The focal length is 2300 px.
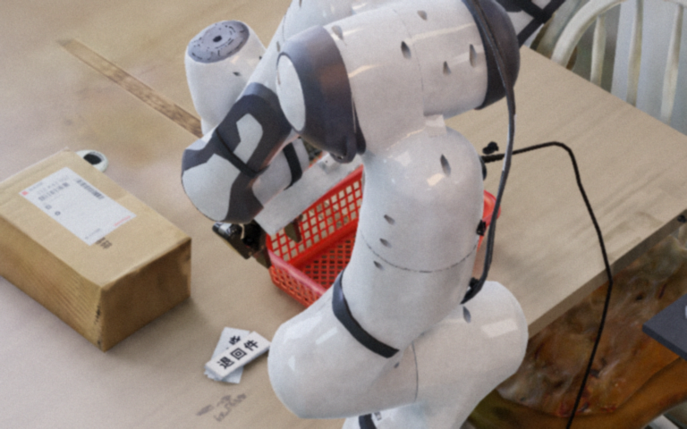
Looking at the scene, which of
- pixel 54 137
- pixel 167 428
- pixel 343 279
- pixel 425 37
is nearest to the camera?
pixel 425 37

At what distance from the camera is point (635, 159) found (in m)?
2.99

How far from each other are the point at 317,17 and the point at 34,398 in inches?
30.42

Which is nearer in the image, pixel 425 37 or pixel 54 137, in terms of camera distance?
pixel 425 37

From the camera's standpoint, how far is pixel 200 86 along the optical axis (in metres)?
2.39

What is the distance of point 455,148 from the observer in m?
1.99

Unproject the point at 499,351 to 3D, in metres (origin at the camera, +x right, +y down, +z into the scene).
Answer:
(0.149, 0.131, 2.192)

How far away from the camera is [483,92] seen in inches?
78.97

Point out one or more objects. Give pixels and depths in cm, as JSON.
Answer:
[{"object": "white return label", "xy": [248, 347], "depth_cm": 269.5}, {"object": "brown cardboard parcel", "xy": [122, 276], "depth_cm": 265.1}]

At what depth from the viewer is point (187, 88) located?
3094mm

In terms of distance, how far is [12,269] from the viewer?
277.0 cm

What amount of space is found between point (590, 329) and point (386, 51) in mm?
1172

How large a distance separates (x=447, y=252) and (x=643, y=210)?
93.9 centimetres

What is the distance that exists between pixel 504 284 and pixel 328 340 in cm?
69.8

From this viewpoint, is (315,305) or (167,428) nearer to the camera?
(315,305)

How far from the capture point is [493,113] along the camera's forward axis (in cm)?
306.0

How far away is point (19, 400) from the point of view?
8.646ft

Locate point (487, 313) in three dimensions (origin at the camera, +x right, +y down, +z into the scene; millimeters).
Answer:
(138, 94, 2190)
